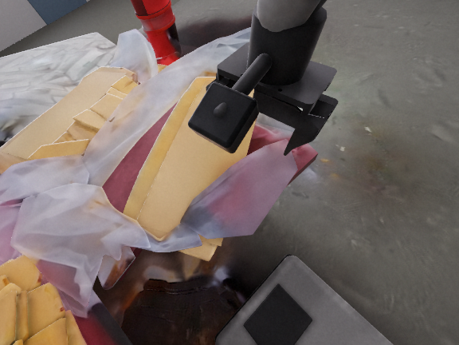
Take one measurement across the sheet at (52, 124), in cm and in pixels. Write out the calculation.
Physical size ≈ 65.4 cm
Opposite edges: (16, 156), (113, 72)
Size in the image = √((113 − 16)² + (156 − 72)²) = 128 px
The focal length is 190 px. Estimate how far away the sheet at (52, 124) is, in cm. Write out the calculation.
Distance from the camera = focal length × physical size ÷ size in the image = 190 × 65.4 ÷ 128 = 97.1 cm
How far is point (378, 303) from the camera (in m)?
0.793
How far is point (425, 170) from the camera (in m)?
1.032
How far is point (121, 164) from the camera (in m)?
0.793
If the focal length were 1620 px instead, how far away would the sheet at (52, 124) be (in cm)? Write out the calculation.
Distance from the camera = focal length × physical size ÷ size in the image = 1620 × 65.4 ÷ 128 = 827.7 cm
